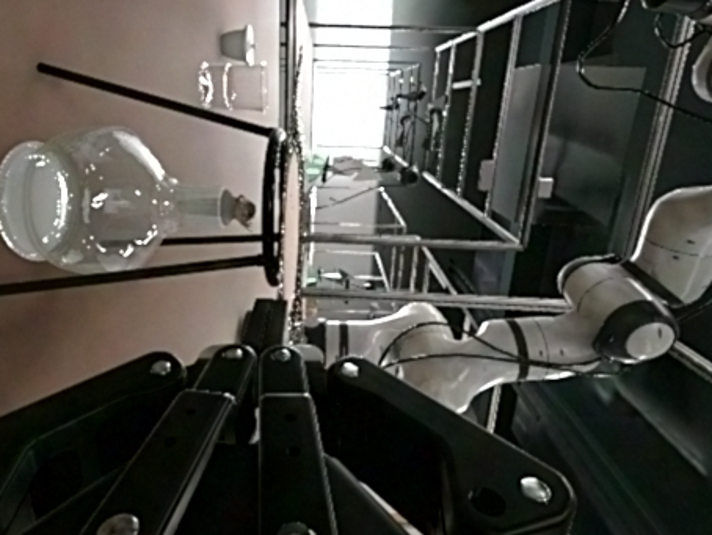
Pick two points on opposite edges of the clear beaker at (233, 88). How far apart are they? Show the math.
True span: about 5.0 cm
Edges: (233, 64), (233, 109)
Span in pixels = 109 - 64 = 45 px
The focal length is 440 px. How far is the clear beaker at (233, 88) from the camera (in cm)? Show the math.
Distance from the camera = focal length * true span / span in pixels = 440 * 5.0 / 45 = 48.9 cm
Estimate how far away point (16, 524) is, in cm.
8.1
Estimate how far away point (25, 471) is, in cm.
8.5
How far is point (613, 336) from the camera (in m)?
0.682
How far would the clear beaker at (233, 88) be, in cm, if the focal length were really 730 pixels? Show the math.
Distance from the camera = focal length * true span / span in pixels = 730 * 5.0 / 45 = 81.1 cm
